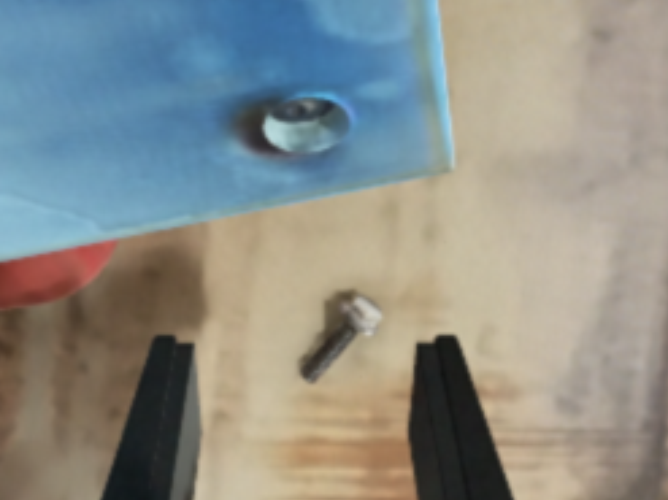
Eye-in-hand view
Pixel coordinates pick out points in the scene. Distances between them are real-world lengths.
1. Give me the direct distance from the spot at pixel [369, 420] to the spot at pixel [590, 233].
3.1 inches
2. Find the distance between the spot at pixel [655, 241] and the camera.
9.2 inches
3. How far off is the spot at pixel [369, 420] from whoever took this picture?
9.6 inches
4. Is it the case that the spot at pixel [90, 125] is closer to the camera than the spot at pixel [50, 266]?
Yep
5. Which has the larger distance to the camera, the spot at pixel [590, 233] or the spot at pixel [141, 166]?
The spot at pixel [590, 233]
